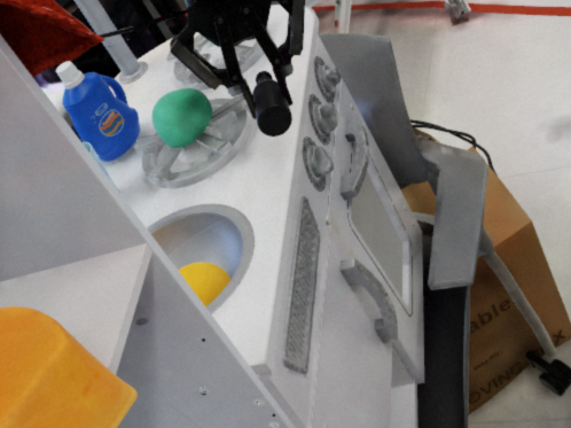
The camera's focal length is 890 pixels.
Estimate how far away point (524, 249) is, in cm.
148.4
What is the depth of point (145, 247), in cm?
61.6
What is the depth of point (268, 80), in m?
0.868
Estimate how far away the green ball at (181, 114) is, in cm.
96.5
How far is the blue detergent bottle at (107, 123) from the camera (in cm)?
103.7
